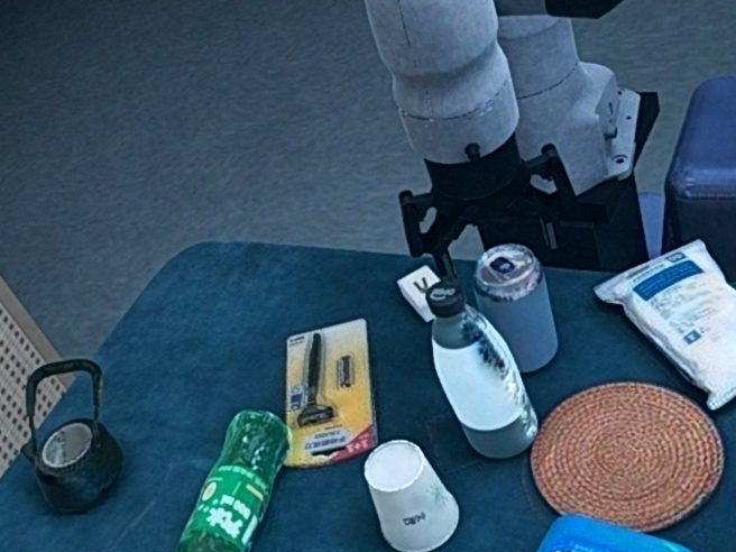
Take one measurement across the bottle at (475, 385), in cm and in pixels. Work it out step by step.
True size ≈ 6.5 cm
Edge pixels: (447, 397), (517, 369)
Size in the image = √((517 − 447)² + (397 − 369)²) = 75 px
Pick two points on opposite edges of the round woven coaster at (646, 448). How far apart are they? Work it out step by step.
True size ≈ 15.7 cm
Edge pixels: (537, 433), (721, 475)
Size in the image = √((721 − 537)² + (475 − 433)²) = 189 px
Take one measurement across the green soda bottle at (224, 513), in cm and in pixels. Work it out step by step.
True size ≈ 6.1 cm
Edge pixels: (197, 502), (257, 527)
Size in the image = √((257 − 197)² + (527 − 502)²) = 65 px
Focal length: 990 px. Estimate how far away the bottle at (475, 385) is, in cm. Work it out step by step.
Distance from the camera = focal length × true size ÷ size in the image = 990 × 6.5 ÷ 75 = 85.8 cm
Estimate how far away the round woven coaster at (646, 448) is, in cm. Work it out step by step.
Distance from the camera = focal length × true size ÷ size in the image = 990 × 15.7 ÷ 189 = 82.2 cm
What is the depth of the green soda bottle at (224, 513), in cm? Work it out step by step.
Distance from the camera = focal length × true size ÷ size in the image = 990 × 6.1 ÷ 65 = 92.9 cm
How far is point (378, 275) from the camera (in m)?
1.16
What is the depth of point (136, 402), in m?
1.15
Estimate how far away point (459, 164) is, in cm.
77.0
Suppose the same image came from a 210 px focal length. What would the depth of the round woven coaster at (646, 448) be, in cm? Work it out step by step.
Distance from the camera = focal length × true size ÷ size in the image = 210 × 15.7 ÷ 189 = 17.4 cm
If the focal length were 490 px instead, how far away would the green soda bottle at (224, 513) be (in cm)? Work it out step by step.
Distance from the camera = focal length × true size ÷ size in the image = 490 × 6.1 ÷ 65 = 46.0 cm
